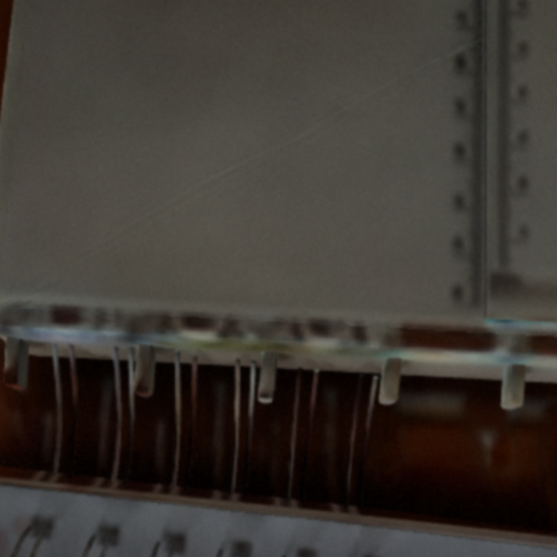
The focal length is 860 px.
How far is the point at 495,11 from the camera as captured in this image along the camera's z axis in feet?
0.600

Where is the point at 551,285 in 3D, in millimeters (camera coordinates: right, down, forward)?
(54, 1, 169)

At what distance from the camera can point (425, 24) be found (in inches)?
7.27

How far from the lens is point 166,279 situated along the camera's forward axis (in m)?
0.170

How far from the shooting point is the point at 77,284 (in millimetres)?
170

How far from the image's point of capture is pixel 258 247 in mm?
172

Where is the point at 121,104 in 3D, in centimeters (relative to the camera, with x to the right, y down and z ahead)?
(-3.2, -3.6, 17.9)

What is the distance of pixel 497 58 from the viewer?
180mm

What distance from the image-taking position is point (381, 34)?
0.604 ft

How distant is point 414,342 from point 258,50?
0.069 meters

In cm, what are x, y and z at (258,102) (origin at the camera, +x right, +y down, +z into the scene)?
(-0.4, -3.6, 18.0)

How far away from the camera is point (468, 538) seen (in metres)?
0.172

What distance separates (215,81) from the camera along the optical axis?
0.593ft

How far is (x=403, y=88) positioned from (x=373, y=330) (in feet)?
0.170

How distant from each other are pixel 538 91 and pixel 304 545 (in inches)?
4.10

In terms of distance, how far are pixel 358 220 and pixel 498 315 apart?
0.033 meters

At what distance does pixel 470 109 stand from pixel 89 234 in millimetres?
82

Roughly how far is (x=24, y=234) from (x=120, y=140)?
0.027 metres
